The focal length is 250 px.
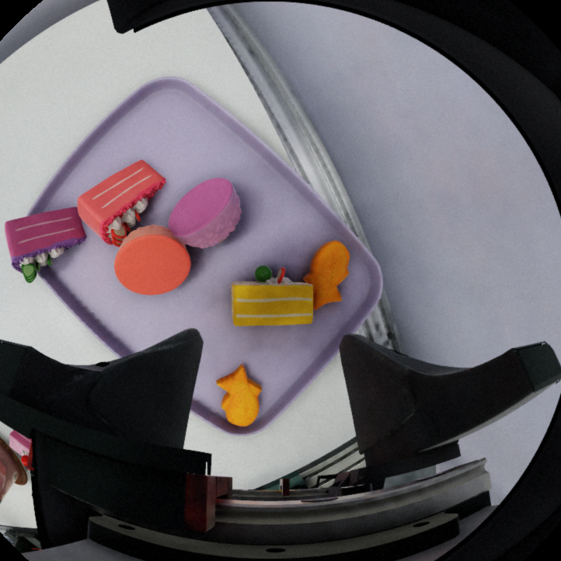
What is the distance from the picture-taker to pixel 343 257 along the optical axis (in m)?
0.224

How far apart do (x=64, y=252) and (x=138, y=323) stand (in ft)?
0.327

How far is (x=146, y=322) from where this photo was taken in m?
0.198

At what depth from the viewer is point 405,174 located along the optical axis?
0.199 metres

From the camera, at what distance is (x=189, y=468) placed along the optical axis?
0.023 meters

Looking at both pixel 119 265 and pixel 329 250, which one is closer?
pixel 119 265

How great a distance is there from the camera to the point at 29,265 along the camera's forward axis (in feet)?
0.424

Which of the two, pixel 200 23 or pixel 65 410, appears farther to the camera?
pixel 200 23

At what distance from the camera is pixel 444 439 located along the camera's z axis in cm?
5.0

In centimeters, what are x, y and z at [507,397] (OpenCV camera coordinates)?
(4.6, 2.3, 3.3)

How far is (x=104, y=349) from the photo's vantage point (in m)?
0.191

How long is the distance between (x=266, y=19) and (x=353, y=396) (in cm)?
41.5

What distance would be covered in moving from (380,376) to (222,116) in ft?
0.755

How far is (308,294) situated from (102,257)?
18.1 cm

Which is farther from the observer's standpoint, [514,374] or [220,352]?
[220,352]

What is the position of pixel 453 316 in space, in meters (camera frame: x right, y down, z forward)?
(0.179, 0.036, 0.220)

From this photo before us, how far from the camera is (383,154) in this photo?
0.210 meters

